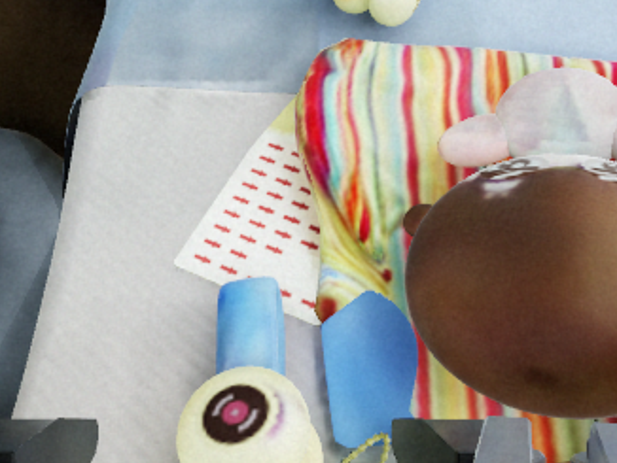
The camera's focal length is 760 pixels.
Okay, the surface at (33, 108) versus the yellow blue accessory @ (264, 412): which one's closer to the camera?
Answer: the yellow blue accessory @ (264, 412)
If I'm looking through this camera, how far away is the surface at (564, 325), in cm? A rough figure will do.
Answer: 22 cm
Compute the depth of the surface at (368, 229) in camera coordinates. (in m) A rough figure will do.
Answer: 0.31 m
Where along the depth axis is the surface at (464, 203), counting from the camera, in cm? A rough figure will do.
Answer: 26 cm
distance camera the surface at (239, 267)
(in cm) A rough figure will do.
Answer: 31 cm
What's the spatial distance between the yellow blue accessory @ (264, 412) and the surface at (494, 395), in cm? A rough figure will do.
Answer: 7 cm
